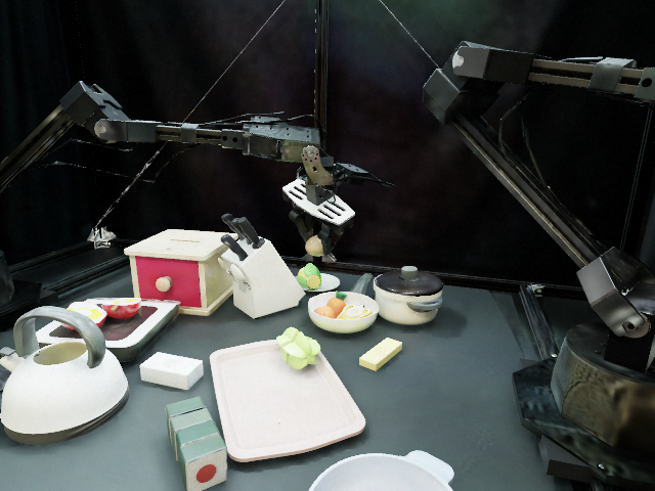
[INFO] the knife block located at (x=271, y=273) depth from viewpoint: 725 millimetres
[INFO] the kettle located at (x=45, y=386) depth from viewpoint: 448 millimetres
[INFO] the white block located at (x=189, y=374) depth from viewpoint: 540 millimetres
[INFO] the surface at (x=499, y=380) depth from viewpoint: 574 millimetres
